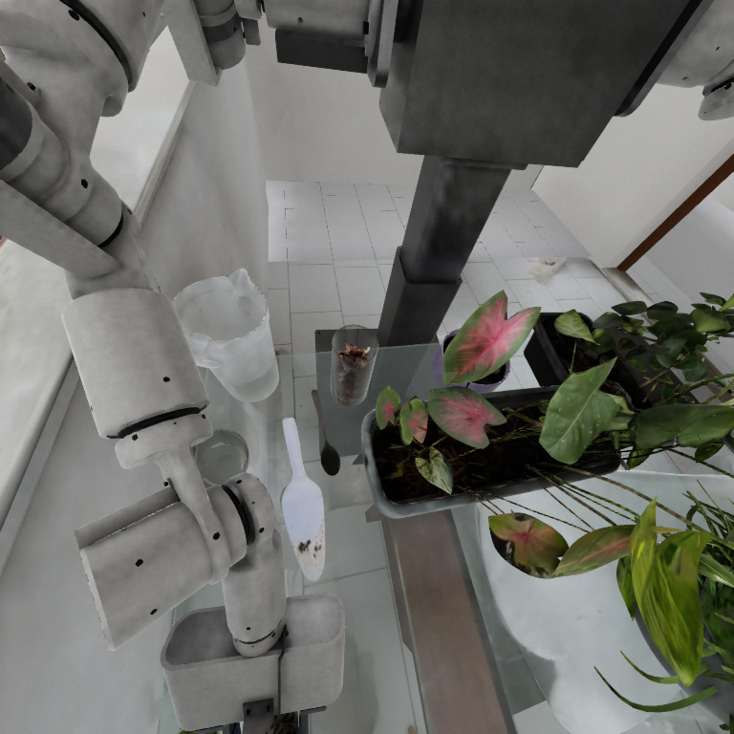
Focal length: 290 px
Farther one, the long grey planter at (x=562, y=424) or the white plastic trowel at (x=296, y=509)?
The white plastic trowel
Can you measure the tall glass container at (x=344, y=383) to the spoon at (x=329, y=463)?
15.4 cm
Please estimate how far the white plastic trowel at (x=296, y=509) lies from the translucent plastic jug at (x=239, y=325).
35.4 cm
Let me know whether pixel (x=151, y=63) is farther from the camera than 40 cm.
Yes
Give the depth of the translucent plastic jug at (x=239, y=325) relative to the camera.
54.9 cm
Distance of the tall glass container at (x=344, y=383) from camera < 73 cm?
Yes
Estimate depth: pixel (x=464, y=327).
37.3 cm
Could you check which is nearer to the camera, pixel (x=599, y=29) or pixel (x=577, y=139)?
Pixel (x=599, y=29)
